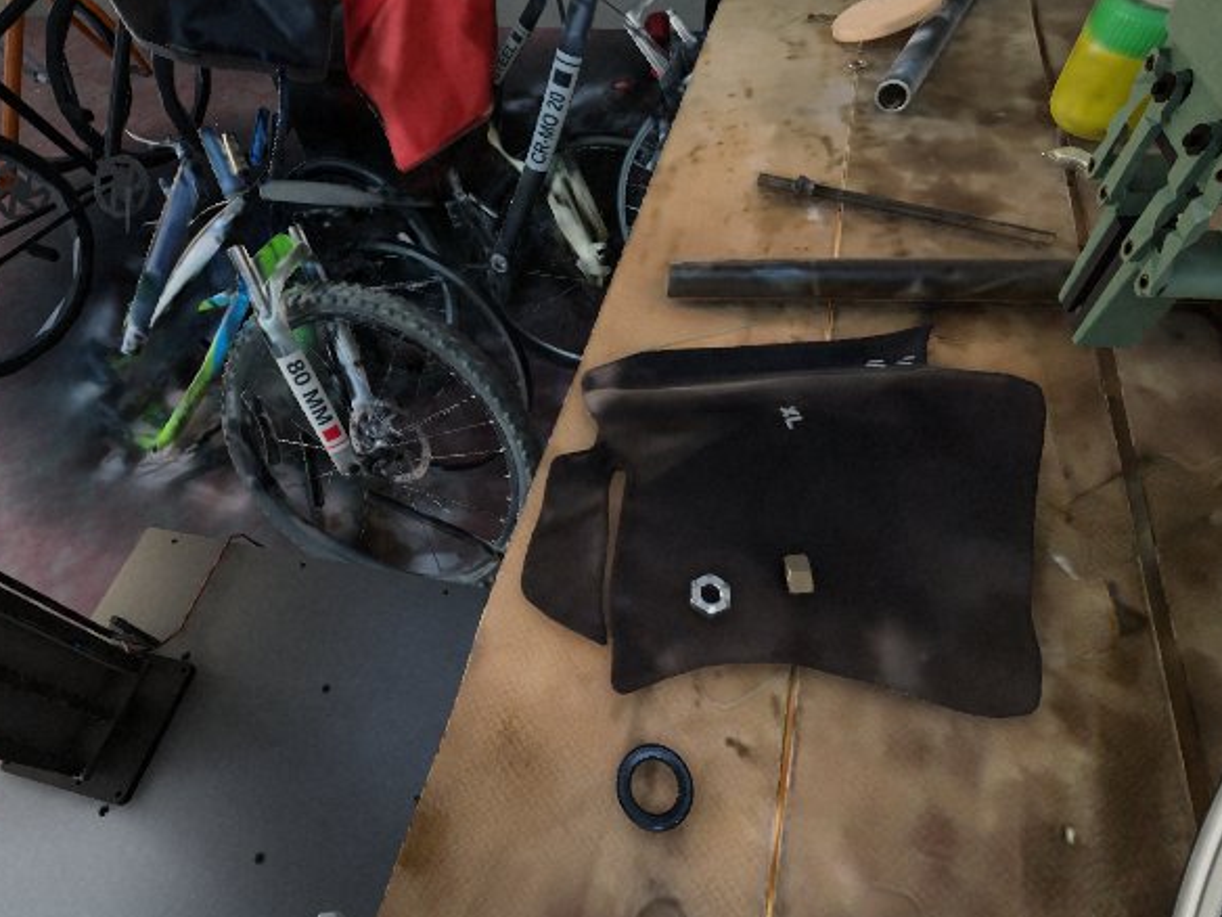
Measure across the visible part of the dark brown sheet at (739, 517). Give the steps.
Physical size ≈ 22.9 cm
Edge pixels: (540, 514), (1033, 522)
Apparent size = √((1033 - 540)² + (522 - 514)²) = 493 px
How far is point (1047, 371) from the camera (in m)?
0.365
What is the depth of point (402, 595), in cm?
93.5
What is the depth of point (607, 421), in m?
0.370
